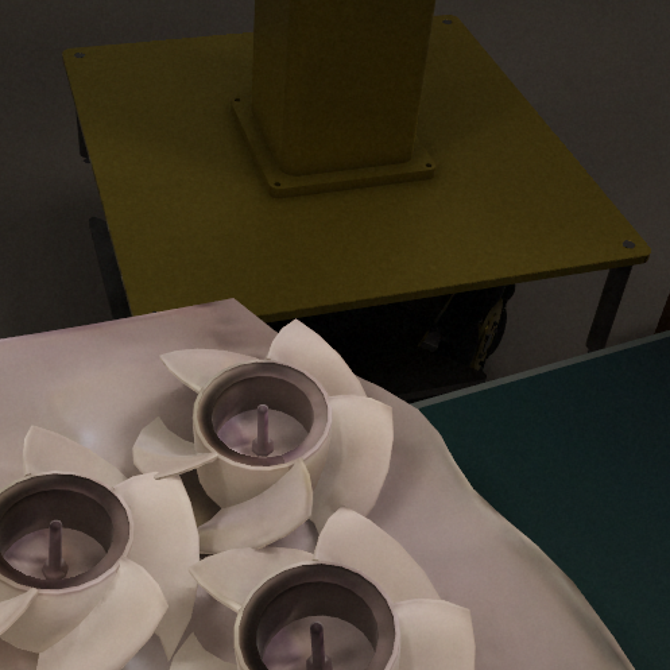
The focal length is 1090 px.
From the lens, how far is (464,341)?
1.147 m

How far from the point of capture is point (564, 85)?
1852 millimetres

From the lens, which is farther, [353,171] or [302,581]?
[353,171]

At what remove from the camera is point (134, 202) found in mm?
1051

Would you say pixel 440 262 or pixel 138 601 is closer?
pixel 138 601

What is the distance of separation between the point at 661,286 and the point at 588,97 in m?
0.484

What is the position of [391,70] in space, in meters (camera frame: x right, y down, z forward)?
(0.054, -0.251, 1.034)

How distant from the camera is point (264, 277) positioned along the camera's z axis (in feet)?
3.234

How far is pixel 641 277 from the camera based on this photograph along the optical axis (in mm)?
1487

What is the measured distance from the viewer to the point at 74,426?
20.2 cm

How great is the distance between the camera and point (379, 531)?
175 mm

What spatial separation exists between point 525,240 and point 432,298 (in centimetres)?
16.4

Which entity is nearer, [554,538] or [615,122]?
[554,538]

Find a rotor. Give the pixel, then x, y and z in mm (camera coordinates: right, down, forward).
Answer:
(326, 449), at (-1, 20, 189)

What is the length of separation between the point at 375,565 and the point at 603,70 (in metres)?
1.854

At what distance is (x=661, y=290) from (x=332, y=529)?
4.502 ft

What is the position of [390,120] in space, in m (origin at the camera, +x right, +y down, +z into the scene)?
(0.054, -0.211, 1.074)

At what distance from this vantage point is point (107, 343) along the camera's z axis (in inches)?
8.48
